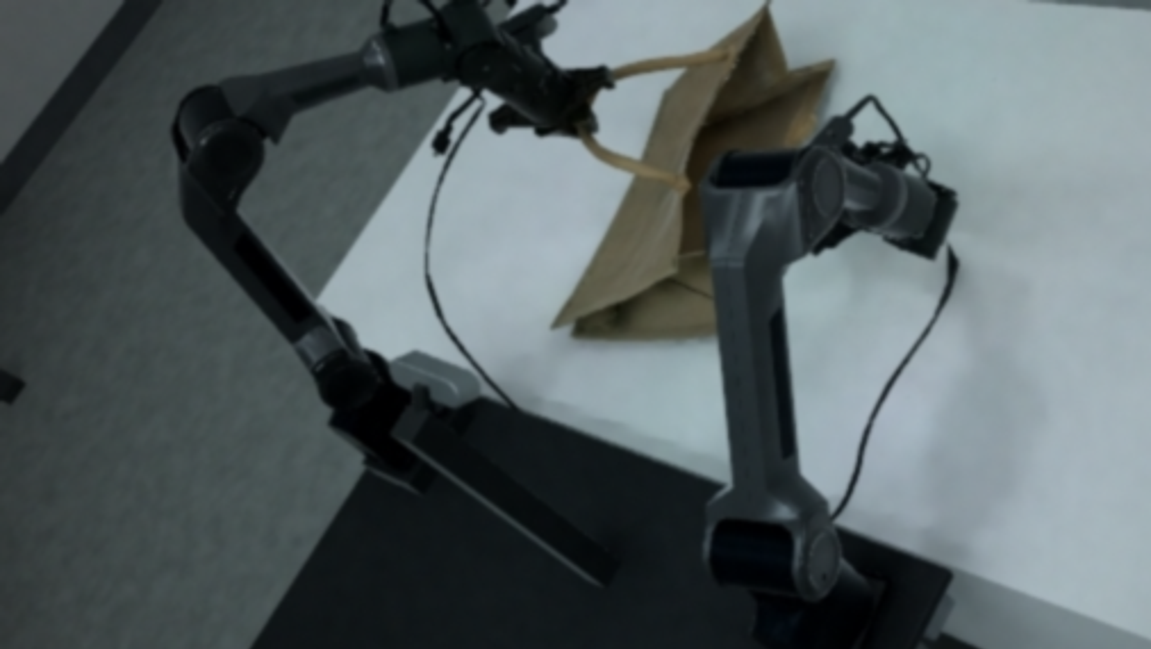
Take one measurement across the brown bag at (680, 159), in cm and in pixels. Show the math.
Physical span: about 41.9 cm
Edge pixels: (594, 341), (748, 18)
Apparent span = sqrt((748 - 594)^2 + (341 - 18)^2) = 358 px
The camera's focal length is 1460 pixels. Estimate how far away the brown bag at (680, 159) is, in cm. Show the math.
Distance = focal length * physical span / apparent span = 1460 * 41.9 / 358 = 170.9 cm
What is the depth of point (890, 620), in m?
1.22
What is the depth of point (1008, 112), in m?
1.56
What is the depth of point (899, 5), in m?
1.73
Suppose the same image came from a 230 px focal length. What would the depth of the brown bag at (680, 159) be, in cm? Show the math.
Distance = focal length * physical span / apparent span = 230 * 41.9 / 358 = 26.9 cm
